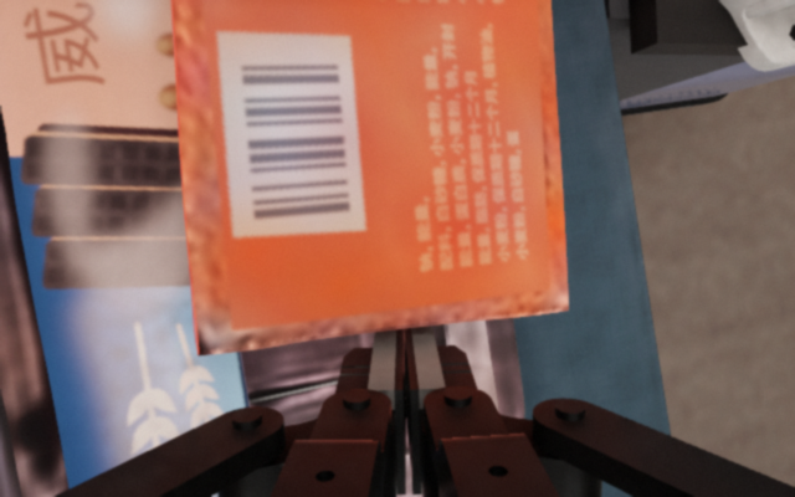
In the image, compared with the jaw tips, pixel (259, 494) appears lower.
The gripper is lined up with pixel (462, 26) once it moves 0.01 m to the right and 0.08 m up.
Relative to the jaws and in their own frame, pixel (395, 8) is 0.00 m to the left, 0.08 m up and 0.01 m forward.
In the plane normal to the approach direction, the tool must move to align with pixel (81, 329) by 0.09 m to the left and 0.00 m up.
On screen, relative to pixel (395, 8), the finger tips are lower.
